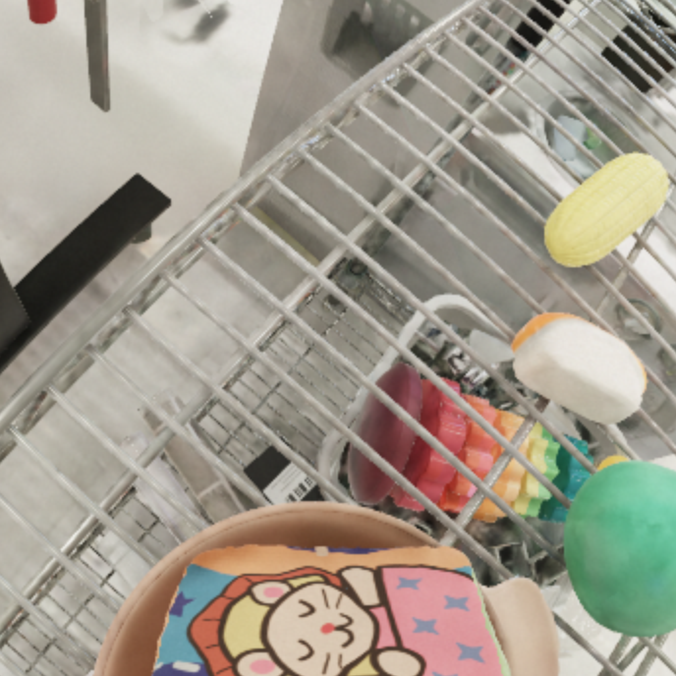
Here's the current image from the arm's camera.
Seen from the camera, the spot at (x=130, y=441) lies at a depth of 29.1 inches.
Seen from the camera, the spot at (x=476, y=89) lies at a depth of 12.4 inches.
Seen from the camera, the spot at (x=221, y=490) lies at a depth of 28.8 inches.
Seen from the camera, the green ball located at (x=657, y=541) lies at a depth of 8.1 inches.
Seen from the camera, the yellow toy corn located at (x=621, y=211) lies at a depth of 10.7 inches.
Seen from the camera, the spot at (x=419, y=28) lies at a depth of 24.3 inches.
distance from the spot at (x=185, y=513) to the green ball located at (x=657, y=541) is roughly 6.4 inches
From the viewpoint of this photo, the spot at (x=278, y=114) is 34.3 inches away.
